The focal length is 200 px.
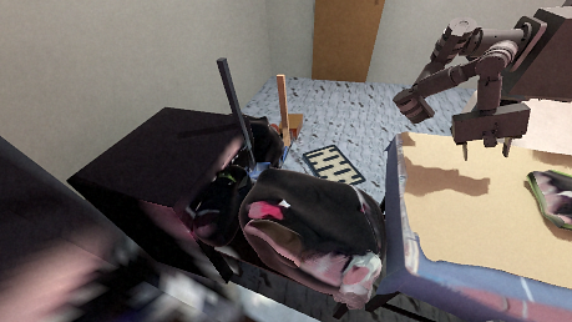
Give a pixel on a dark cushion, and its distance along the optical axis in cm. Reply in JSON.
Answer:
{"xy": [284, 241], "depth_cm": 59.9}

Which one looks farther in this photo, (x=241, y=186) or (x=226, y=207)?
(x=241, y=186)

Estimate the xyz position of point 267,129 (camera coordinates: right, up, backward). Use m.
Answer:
(-0.134, 0.196, -1.243)

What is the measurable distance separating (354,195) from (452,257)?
0.372 meters

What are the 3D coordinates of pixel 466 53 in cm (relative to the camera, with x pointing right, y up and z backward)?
(69.5, 42.0, -84.1)

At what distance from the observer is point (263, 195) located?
77.9 cm

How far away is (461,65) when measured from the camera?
649mm

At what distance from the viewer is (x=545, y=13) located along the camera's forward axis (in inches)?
30.16

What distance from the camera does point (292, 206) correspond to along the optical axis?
723 mm

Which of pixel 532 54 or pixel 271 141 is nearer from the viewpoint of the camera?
pixel 532 54

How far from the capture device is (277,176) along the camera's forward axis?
94.4 cm

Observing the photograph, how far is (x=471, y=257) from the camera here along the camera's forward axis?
0.566m

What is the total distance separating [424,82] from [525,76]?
40.9 cm

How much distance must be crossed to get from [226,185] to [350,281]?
0.598m

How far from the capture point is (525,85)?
0.823 meters

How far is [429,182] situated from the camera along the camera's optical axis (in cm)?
74.5

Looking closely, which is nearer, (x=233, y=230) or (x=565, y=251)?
(x=565, y=251)

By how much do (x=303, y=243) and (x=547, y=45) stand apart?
3.410 feet
